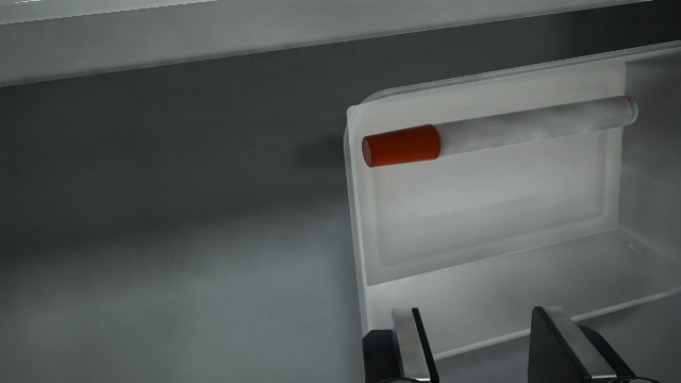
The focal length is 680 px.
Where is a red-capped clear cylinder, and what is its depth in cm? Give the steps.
Location: (492, 131)
Endpoints: (497, 114), (503, 146)
Span in pixels = sqrt((503 - 497)^2 + (146 - 114)^2) = 33 px
Real span: about 1.5 cm
Distance = focal length * real span / span in pixels = 680 * 1.5 / 33 = 30.9 cm
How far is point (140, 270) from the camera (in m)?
0.29
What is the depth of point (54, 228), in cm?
27.0
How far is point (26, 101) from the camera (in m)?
0.25
